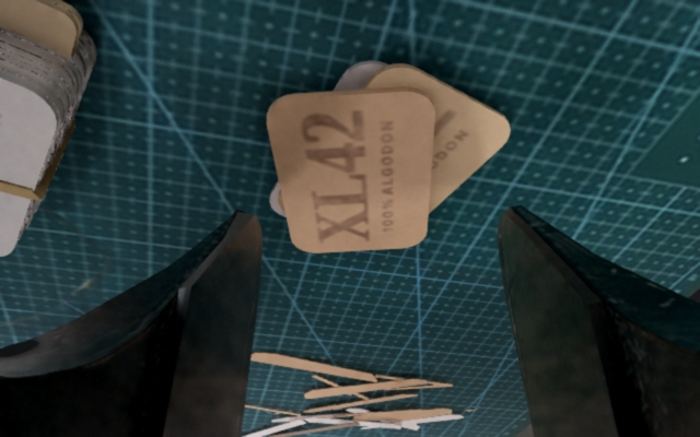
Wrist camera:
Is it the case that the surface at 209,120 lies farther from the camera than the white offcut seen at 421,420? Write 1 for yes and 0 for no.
0
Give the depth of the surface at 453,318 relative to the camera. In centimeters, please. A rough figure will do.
23 centimeters.
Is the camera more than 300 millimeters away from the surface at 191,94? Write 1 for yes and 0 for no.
0
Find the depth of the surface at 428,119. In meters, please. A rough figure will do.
0.14 meters.
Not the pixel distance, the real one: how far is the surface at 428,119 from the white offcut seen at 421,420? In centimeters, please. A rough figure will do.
20 centimeters.
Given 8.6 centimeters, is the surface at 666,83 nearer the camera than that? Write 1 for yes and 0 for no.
0
